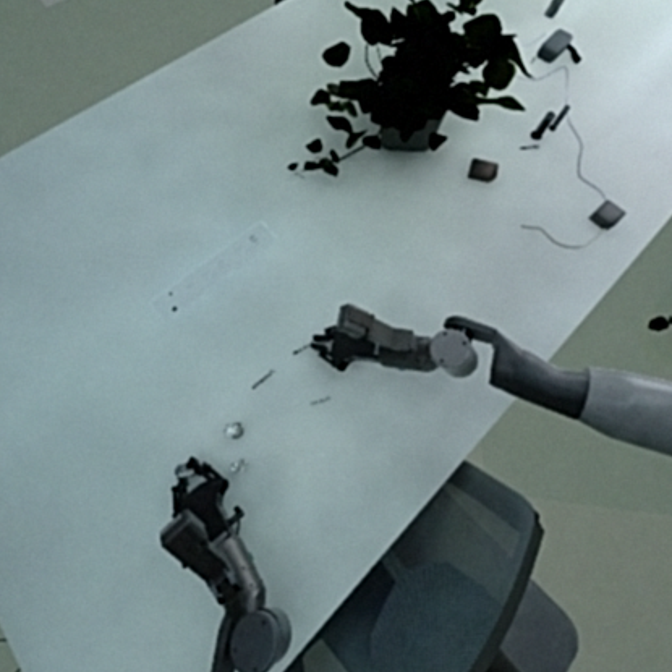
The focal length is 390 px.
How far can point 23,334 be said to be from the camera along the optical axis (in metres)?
0.743

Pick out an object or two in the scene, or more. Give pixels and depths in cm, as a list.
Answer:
- potted plant (399,96): 66.5 cm
- clear flat strip (209,267): 79.3 cm

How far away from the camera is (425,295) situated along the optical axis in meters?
0.816

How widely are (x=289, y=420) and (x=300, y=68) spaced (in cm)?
89.9

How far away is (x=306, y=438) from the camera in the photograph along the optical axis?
742 mm

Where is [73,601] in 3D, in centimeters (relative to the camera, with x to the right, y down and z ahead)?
(-41.5, 38.6, 66.8)

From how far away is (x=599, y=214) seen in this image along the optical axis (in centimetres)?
85.2

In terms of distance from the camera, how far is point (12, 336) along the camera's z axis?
74.1 cm

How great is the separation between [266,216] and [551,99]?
824mm

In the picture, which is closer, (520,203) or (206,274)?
(206,274)

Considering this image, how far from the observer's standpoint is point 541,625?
1146mm

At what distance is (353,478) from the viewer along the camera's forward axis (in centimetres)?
73.4

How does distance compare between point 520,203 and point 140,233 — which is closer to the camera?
point 140,233

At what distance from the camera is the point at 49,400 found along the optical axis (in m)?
0.723

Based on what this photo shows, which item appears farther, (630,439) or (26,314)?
(26,314)

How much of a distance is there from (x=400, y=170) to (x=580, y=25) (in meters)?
0.789

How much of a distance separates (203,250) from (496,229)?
654 millimetres

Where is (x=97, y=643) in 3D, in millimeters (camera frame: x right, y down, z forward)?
(-366, 436, 661)
